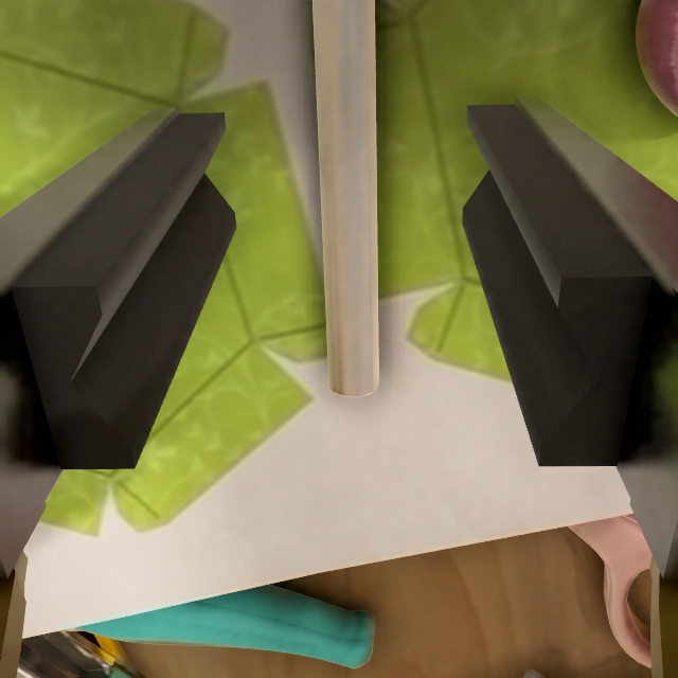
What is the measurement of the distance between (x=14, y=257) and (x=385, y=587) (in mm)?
186

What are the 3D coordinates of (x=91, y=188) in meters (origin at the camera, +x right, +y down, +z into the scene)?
(-0.029, -0.017, 0.087)

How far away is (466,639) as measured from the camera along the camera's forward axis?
23.6 cm

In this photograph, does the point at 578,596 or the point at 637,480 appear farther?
the point at 578,596

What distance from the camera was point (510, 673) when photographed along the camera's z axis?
0.790 ft

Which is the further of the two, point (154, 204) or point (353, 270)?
point (353, 270)

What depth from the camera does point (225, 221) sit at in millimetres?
125

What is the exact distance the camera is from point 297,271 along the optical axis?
163 mm

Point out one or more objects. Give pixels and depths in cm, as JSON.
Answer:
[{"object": "white glue stick", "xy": [346, 189], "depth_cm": 14.1}]

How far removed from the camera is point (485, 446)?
0.576ft

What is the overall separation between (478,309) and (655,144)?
4.7 cm

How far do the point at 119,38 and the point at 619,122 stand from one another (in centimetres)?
9.8

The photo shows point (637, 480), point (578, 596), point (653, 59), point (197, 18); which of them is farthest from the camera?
point (578, 596)

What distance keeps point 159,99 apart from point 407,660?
189 mm

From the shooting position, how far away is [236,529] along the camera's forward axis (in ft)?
0.63

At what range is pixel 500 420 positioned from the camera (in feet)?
0.57

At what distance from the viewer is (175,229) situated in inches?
4.21

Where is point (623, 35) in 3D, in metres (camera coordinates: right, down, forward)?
(0.051, -0.055, 0.136)
